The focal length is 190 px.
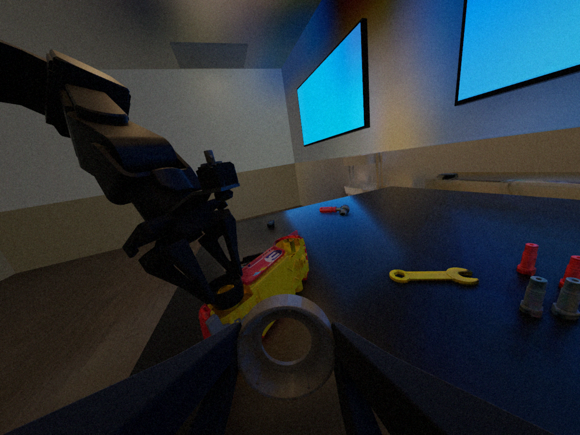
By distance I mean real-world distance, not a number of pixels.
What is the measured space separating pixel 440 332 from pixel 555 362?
0.096 m

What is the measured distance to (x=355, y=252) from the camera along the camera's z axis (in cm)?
47.3

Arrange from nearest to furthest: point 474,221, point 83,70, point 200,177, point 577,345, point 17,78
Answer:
point 200,177 < point 577,345 < point 83,70 < point 17,78 < point 474,221

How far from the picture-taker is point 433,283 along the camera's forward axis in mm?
329

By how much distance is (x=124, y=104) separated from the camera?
314 millimetres

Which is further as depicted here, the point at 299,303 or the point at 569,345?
the point at 569,345

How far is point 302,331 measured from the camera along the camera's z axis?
27.9 centimetres

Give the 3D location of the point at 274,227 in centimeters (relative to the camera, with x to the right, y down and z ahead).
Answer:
(-6.3, 4.1, 75.1)

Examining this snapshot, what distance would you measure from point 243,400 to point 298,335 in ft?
0.319

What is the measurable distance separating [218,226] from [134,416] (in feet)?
0.717

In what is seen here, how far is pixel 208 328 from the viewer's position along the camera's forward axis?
19.8cm

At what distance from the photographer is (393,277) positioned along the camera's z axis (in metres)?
0.352

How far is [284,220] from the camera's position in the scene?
32.17 inches

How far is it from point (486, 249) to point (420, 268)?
0.167m

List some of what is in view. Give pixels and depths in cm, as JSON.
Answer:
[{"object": "grey bolt", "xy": [537, 289], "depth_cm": 23.7}, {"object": "black wheel", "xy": [222, 299], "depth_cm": 20.7}, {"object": "yellow toy wrench", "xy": [445, 275], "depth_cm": 33.7}, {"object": "red bolt", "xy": [529, 249], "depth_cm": 30.7}, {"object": "grey hubcap", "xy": [280, 373], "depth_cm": 7.7}, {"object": "pale rack", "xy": [364, 161], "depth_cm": 163.2}]

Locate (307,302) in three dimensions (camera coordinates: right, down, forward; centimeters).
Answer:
(0.7, 3.4, 7.4)

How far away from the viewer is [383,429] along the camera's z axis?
0.556 ft

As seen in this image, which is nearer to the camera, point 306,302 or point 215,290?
point 306,302
